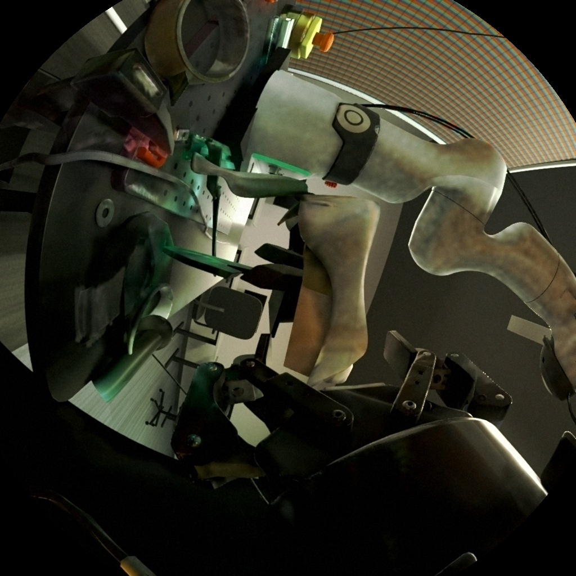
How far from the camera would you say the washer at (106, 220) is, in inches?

4.4 inches

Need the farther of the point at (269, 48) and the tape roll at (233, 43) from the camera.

the point at (269, 48)

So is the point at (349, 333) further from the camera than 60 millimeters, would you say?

yes

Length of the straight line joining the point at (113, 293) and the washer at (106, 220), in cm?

5.3 centimeters

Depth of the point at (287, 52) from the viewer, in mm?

179 millimeters

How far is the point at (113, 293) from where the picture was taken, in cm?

13.3 centimeters

